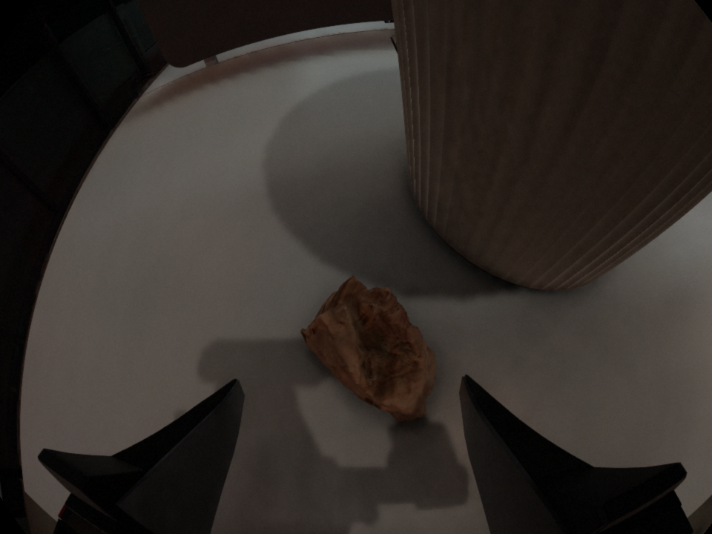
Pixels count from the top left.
Give the depth of the spot at <506, 38> relative to the camera. Report lengths in cm. Reply in plain English.

The camera is 5.7 centimeters from the spot at <506, 38>.

Give the depth of the spot at <373, 324> relative to the camera. Report lengths in cm. Reply in plain English.

The camera is 13.0 centimeters from the spot at <373, 324>.

Give the depth of the spot at <211, 469> relative to the camera. Report lengths in cm. Reply in plain English.

The camera is 7.6 centimeters from the spot at <211, 469>.

Give the depth of the spot at <497, 514> relative to the camera. Report lengths in cm. Reply in plain English.

The camera is 5.8 centimeters from the spot at <497, 514>.

